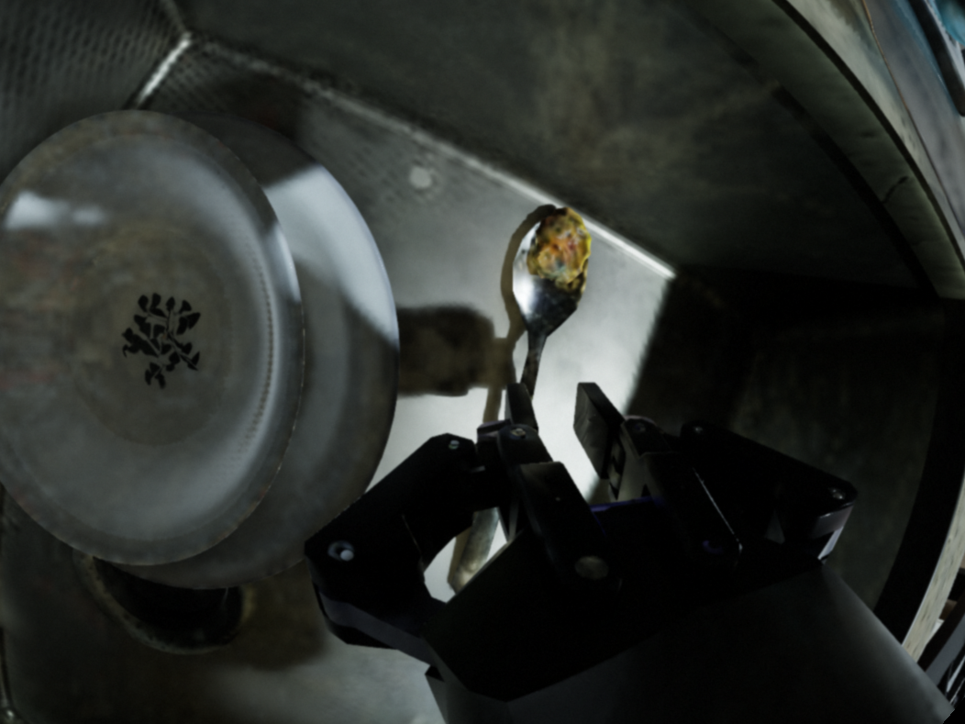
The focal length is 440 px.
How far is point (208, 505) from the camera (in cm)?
10.9
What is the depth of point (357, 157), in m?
0.192
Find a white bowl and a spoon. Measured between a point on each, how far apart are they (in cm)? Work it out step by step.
White bowl: pixel (92, 321), depth ~ 14.4 cm
Spoon: pixel (564, 245), depth ~ 19.7 cm
Difference in the image plane ~ 21.3 cm
Depth difference = 19.7 - 14.4 = 5.3 cm
Total distance = sqrt(difference in the image plane**2 + depth difference**2) = sqrt(21.3**2 + 5.3**2) = 21.9 cm
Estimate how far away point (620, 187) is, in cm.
18.2
